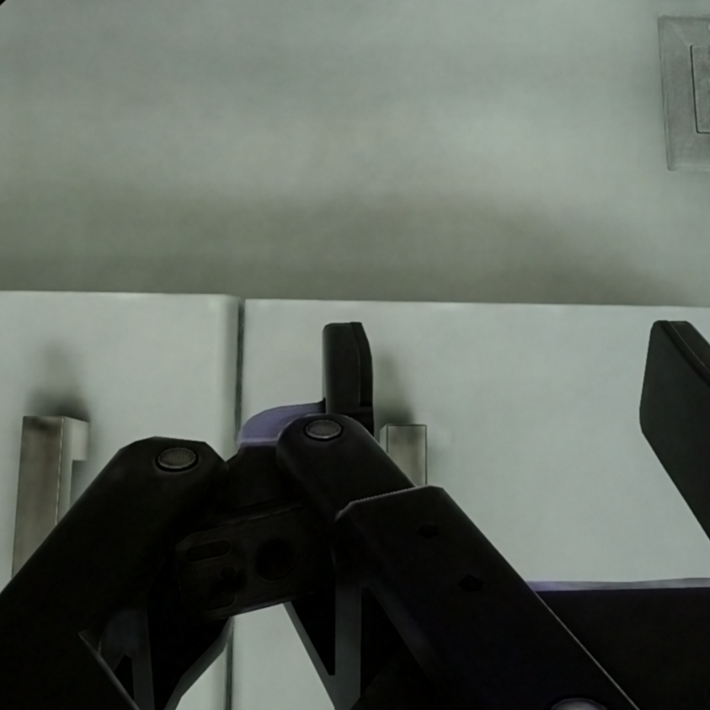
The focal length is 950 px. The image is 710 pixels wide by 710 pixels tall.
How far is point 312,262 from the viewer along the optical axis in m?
0.65

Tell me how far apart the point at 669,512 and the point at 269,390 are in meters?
0.14

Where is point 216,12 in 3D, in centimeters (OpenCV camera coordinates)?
(-10.1, -24.9, 67.6)

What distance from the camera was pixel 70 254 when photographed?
64.9cm

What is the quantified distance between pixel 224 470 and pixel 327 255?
1.786 feet

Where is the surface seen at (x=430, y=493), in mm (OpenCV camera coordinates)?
(8, 15, 102)

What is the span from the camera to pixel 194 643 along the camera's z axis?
0.396 feet

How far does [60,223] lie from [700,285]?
1.472 feet

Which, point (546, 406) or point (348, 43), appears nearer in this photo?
point (546, 406)

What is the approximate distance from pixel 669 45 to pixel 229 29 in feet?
1.05

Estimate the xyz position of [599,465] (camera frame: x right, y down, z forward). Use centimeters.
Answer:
(8.0, 3.6, 31.1)

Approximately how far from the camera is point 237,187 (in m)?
0.66

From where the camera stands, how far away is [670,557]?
30.8 cm

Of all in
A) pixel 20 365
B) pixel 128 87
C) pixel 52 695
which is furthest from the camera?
pixel 128 87

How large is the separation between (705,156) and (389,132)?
227 millimetres

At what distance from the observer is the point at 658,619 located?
0.316 ft

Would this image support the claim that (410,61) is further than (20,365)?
Yes

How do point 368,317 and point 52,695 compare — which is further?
point 368,317

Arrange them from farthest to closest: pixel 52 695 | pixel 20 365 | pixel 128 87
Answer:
1. pixel 128 87
2. pixel 20 365
3. pixel 52 695

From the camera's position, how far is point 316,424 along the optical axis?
4.85 inches

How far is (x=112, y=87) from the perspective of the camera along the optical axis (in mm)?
665

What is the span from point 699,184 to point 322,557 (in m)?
0.62

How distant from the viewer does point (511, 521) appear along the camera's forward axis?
0.31 metres
